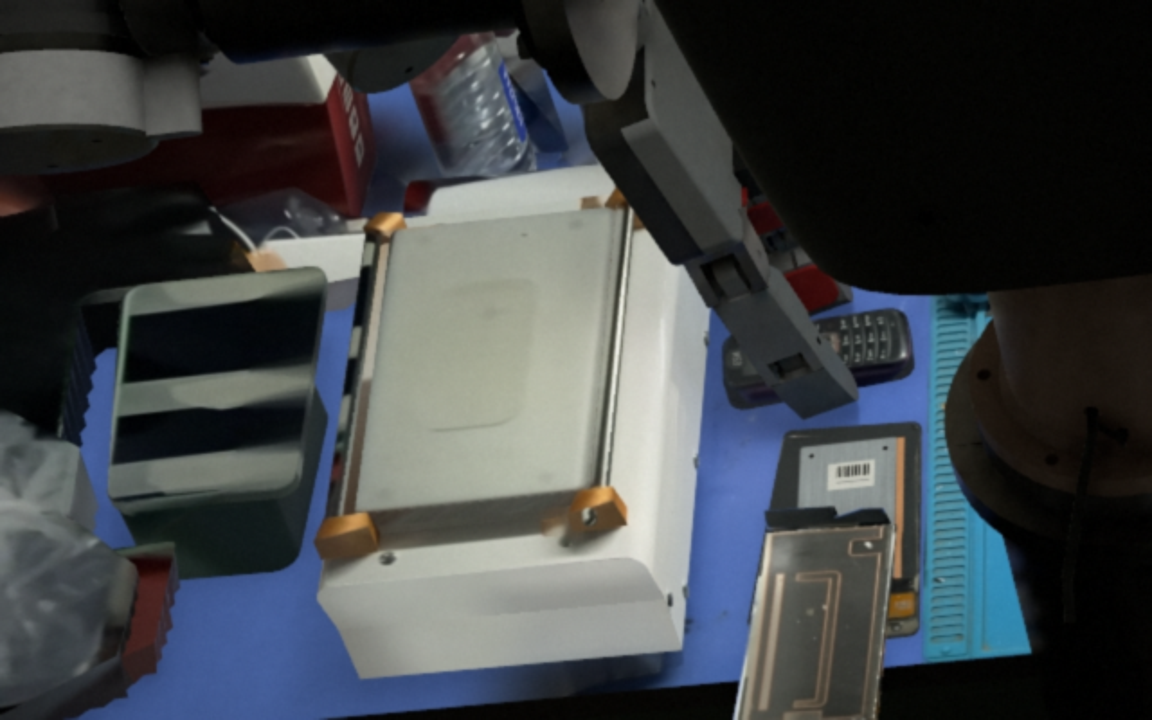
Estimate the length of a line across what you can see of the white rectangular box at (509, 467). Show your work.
True span: about 27.9 cm
Edges: (494, 667), (529, 203)
Apparent span = sqrt((529 - 494)^2 + (667 - 203)^2) = 465 px
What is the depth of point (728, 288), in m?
2.180
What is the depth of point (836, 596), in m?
2.180
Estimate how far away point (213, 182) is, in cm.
249.2
